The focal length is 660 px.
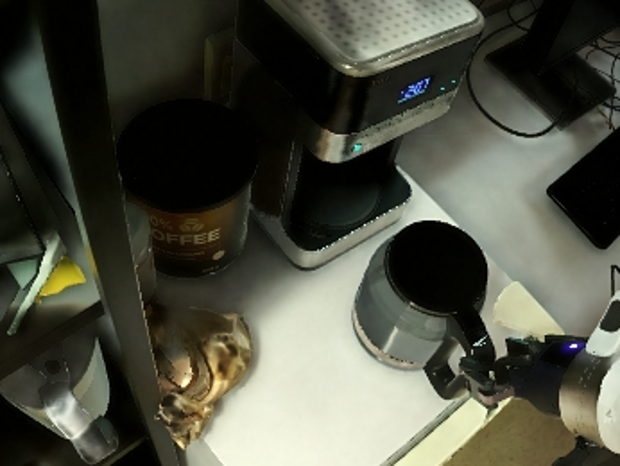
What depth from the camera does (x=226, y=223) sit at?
77.7 centimetres

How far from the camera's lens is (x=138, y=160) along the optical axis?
0.74m

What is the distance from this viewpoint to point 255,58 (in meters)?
0.70

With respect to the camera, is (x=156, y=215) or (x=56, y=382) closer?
(x=56, y=382)

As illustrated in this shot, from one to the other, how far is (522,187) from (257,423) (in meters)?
0.71

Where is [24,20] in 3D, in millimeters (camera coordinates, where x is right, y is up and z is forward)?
(-182, 135, 378)

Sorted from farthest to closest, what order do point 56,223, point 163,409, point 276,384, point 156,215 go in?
point 276,384, point 156,215, point 163,409, point 56,223

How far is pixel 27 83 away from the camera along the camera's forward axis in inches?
17.83

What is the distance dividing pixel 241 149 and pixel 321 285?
21.9 centimetres

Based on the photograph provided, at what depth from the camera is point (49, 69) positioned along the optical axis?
0.27 m

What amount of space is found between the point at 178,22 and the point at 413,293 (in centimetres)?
42.1

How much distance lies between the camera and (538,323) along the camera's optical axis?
87.1 cm

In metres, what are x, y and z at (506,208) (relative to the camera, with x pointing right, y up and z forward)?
(0.356, 0.046, 1.162)

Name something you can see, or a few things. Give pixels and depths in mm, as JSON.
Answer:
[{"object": "dark coffee canister", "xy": [181, 192], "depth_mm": 723}, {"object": "coffee pot", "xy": [418, 307], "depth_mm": 699}]

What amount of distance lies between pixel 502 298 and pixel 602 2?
1.995 ft

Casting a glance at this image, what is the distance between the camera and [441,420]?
0.80 m

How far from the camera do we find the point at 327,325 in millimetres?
839

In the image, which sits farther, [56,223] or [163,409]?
[163,409]
